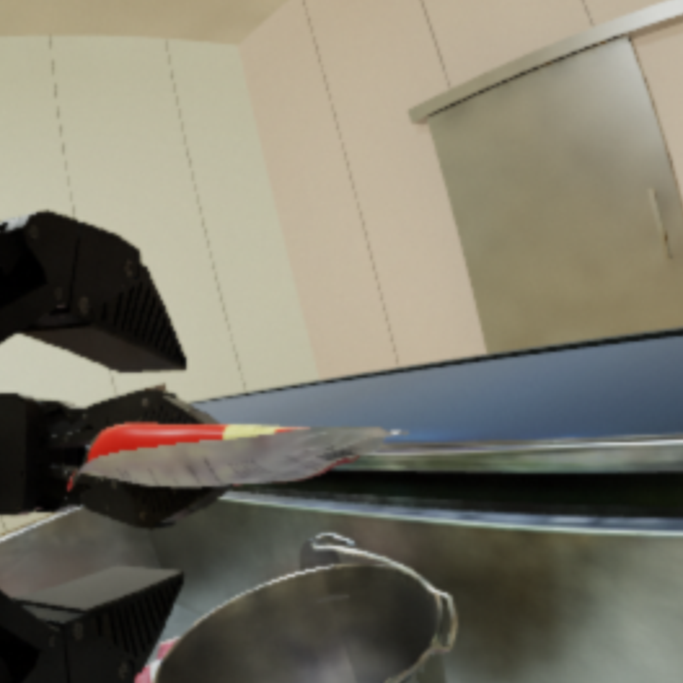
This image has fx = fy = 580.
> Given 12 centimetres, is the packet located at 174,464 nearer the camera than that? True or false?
False
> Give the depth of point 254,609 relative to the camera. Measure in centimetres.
46.9 centimetres
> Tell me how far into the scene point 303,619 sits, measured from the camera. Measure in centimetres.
48.0 centimetres
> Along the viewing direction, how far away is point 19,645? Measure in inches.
4.0 inches
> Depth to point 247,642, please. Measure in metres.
0.456 metres
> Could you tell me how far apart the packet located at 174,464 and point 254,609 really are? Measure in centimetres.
28.5 centimetres
